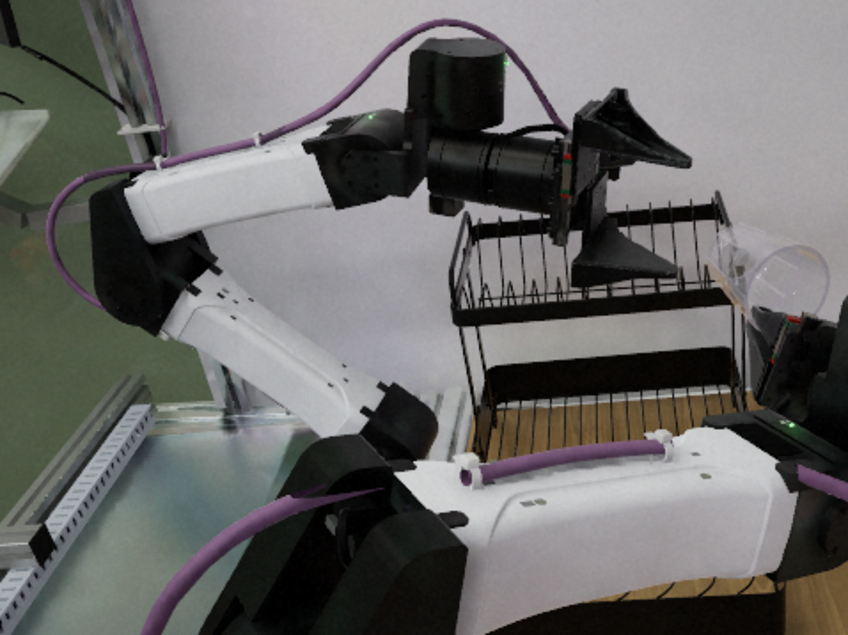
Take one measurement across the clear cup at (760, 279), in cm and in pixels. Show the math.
Real size ≈ 8.8 cm
Edges: (706, 257), (822, 304)
Size in pixels = sqrt((822 - 706)^2 + (304 - 257)^2) = 125 px
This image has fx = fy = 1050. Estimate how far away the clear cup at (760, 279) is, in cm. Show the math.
Distance from the camera = focal length * real size / size in pixels = 1050 * 8.8 / 125 = 73.9 cm
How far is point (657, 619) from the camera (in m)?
0.85
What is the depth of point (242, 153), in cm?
84.9
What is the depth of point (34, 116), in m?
1.06
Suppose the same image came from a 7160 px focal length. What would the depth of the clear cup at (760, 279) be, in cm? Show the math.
Distance from the camera = focal length * real size / size in pixels = 7160 * 8.8 / 125 = 504.1 cm
